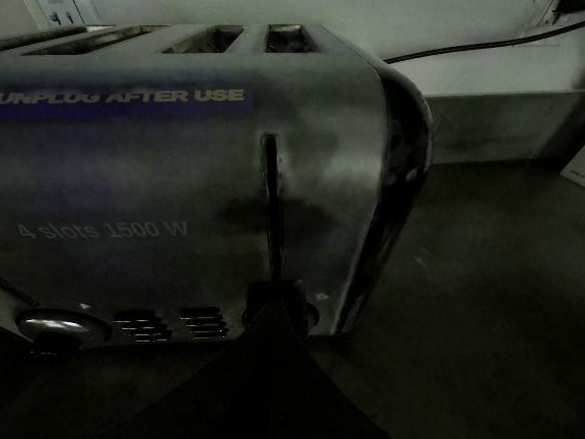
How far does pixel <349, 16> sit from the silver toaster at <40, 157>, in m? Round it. Approx. 0.33 metres.
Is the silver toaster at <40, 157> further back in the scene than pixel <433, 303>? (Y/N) N.
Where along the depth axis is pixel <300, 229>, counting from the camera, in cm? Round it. Approx. 10 centimetres.
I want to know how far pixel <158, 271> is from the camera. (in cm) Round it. Approx. 12 centimetres.
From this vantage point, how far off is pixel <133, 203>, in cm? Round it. Approx. 9 centimetres.
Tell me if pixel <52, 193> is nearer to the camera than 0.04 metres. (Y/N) N.
